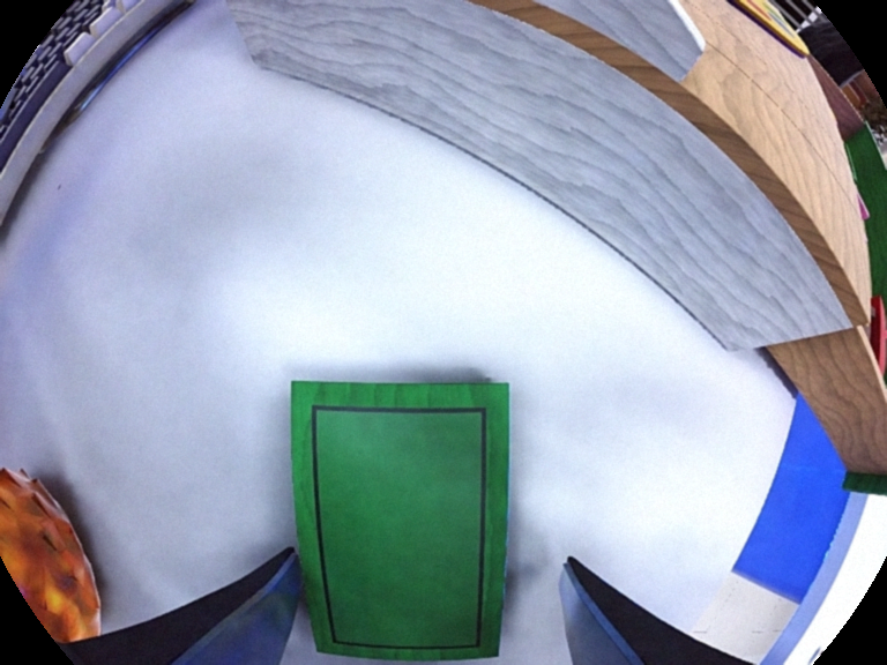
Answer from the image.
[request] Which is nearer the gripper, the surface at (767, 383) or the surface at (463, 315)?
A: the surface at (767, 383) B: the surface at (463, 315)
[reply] B
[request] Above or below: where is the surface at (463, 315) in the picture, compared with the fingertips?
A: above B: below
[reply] A
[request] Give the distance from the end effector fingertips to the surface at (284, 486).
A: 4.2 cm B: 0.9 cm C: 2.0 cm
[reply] A
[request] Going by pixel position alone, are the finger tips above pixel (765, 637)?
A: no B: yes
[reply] B
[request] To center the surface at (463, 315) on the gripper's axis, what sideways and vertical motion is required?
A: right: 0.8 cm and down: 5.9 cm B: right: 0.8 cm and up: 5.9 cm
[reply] B
